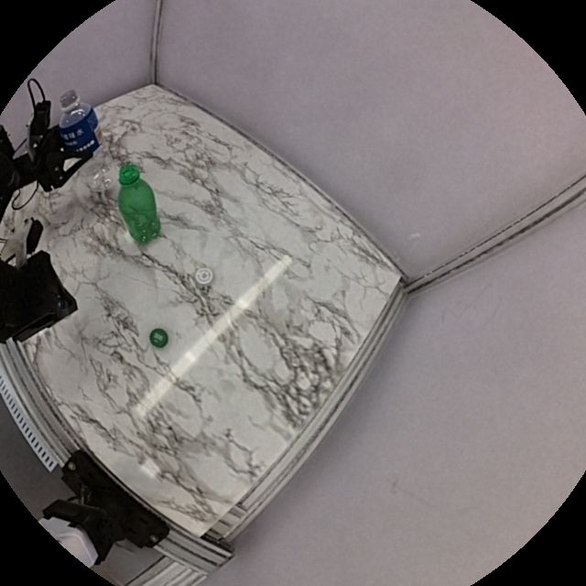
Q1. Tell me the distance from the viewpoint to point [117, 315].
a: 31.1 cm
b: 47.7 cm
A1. a

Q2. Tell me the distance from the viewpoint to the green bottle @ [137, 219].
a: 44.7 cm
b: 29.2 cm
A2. b

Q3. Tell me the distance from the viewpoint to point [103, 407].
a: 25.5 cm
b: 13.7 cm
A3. a

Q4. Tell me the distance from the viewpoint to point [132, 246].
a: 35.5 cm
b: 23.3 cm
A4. a

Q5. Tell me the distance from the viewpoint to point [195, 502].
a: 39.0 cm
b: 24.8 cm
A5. b

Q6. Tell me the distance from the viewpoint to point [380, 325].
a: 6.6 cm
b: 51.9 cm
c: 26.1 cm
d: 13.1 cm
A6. b

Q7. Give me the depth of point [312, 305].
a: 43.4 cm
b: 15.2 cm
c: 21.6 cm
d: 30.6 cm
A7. a

